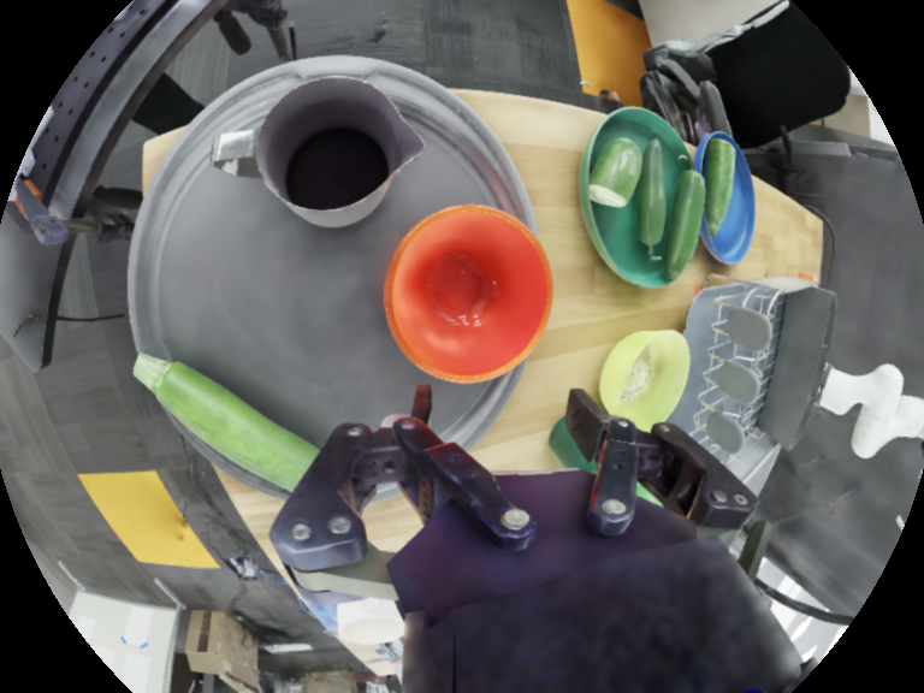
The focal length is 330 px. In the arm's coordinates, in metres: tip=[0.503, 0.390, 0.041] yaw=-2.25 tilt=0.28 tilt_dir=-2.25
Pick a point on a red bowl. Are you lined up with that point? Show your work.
Red bowl: pixel (483, 303)
Where the gripper would land: (459, 356)
Gap right in the picture: about 0.025 m
Gap up in the picture: about 0.033 m
Picture right, in the arm's axes = (cos(yaw), sin(yaw)) = (cos(-2.25), sin(-2.25)) = (-0.628, -0.778)
Picture up, in the arm's axes = (-sin(yaw), cos(yaw)) = (0.778, -0.628)
Move = gap right * picture right + gap up * picture up = 0.025 * (-0.628, -0.778) + 0.033 * (0.778, -0.628) = (0.010, -0.040) m
Target = tip + move = (0.503, 0.390) + (0.010, -0.040) = (0.513, 0.350) m
Distance to move = sqrt(0.010^2 + (-0.040)^2) = 0.041 m
Lined up (within 0.02 m)? 0.041 >= 0.02, so no
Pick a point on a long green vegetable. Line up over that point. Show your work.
Long green vegetable: pixel (677, 259)
Where the gripper would land: (459, 356)
Gap right in the picture: about 0.230 m
Gap up in the picture: about 0.087 m
Picture right, in the arm's axes = (cos(yaw), sin(yaw)) = (cos(-2.25), sin(-2.25)) = (-0.628, -0.778)
Picture up, in the arm's axes = (-sin(yaw), cos(yaw)) = (0.778, -0.628)
Move = gap right * picture right + gap up * picture up = 0.230 * (-0.628, -0.778) + 0.087 * (0.778, -0.628) = (-0.077, -0.234) m
Target = tip + move = (0.503, 0.390) + (-0.077, -0.234) = (0.426, 0.156) m
Distance to move = sqrt((-0.077)^2 + (-0.234)^2) = 0.246 m
Lined up before moving (within 0.02 m)? 0.246 >= 0.02, so no
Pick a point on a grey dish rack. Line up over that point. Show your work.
Grey dish rack: pixel (732, 379)
Where the gripper would land: (459, 356)
Gap right in the picture: about 0.285 m
Gap up in the picture: about -0.025 m
Picture right, in the arm's axes = (cos(yaw), sin(yaw)) = (cos(-2.25), sin(-2.25)) = (-0.628, -0.778)
Picture up, in the arm's axes = (-sin(yaw), cos(yaw)) = (0.778, -0.628)
Move = gap right * picture right + gap up * picture up = 0.285 * (-0.628, -0.778) + (-0.025) * (0.778, -0.628) = (-0.198, -0.206) m
Target = tip + move = (0.503, 0.390) + (-0.198, -0.206) = (0.305, 0.184) m
Distance to move = sqrt((-0.198)^2 + (-0.206)^2) = 0.286 m
Lined up before moving (within 0.02 m)? 0.286 >= 0.02, so no
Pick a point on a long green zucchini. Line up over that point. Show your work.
Long green zucchini: pixel (193, 389)
Where the gripper would land: (459, 356)
Gap right in the picture: about -0.192 m
Gap up in the picture: about -0.012 m
Picture right, in the arm's axes = (cos(yaw), sin(yaw)) = (cos(-2.25), sin(-2.25)) = (-0.628, -0.778)
Picture up, in the arm's axes = (-sin(yaw), cos(yaw)) = (0.778, -0.628)
Move = gap right * picture right + gap up * picture up = -0.192 * (-0.628, -0.778) + (-0.012) * (0.778, -0.628) = (0.111, 0.157) m
Target = tip + move = (0.503, 0.390) + (0.111, 0.157) = (0.614, 0.547) m
Distance to move = sqrt(0.111^2 + 0.157^2) = 0.192 m
Lined up before moving (within 0.02 m)? 0.192 >= 0.02, so no
